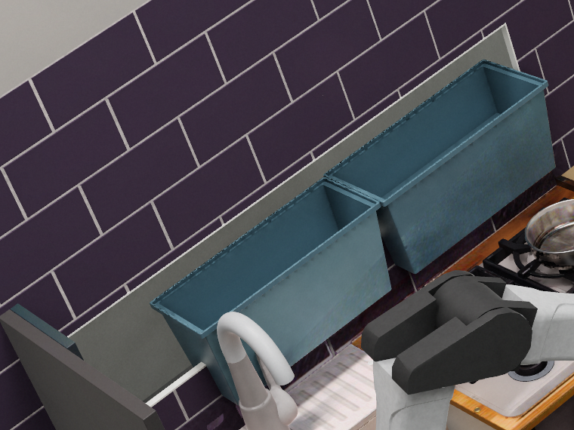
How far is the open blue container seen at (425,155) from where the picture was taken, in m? About 2.24 m
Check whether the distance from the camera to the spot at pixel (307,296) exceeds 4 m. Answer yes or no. No
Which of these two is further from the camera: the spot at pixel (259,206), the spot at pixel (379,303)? The spot at pixel (259,206)
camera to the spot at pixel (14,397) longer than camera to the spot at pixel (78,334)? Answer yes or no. No
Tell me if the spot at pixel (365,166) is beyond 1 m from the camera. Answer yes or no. Yes
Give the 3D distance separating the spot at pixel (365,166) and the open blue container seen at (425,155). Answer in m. About 0.09 m
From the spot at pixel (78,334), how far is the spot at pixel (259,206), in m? About 0.42 m
